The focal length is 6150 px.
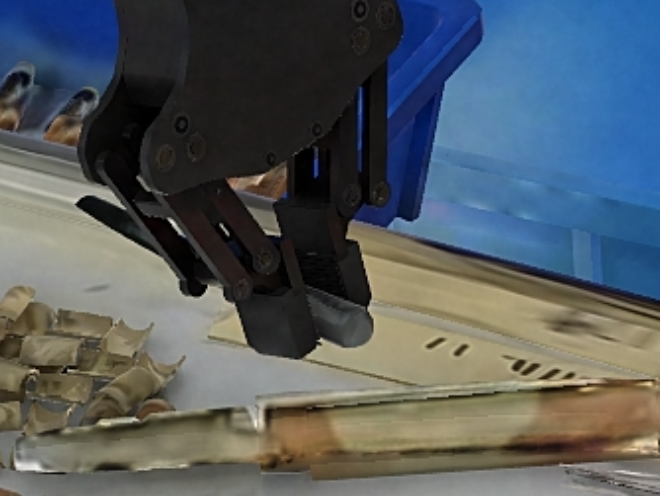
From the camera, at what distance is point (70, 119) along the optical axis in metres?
2.29

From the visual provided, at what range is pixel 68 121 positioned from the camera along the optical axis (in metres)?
2.29

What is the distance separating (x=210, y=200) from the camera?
146.4 cm

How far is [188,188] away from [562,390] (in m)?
0.13

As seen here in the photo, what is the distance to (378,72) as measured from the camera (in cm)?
150.2

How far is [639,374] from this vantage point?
158.9cm

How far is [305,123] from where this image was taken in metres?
1.48

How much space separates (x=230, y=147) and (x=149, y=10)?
0.04 m

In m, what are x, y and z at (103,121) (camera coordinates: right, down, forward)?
(-0.054, -0.030, 1.462)

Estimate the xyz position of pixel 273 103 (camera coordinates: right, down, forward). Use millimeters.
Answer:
(-13, -35, 1471)

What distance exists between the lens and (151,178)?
144.6 centimetres

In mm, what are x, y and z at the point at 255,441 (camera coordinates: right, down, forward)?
(-19, 49, 1551)

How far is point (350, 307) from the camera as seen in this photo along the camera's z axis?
1.49 meters

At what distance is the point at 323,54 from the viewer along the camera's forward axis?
148.2 centimetres
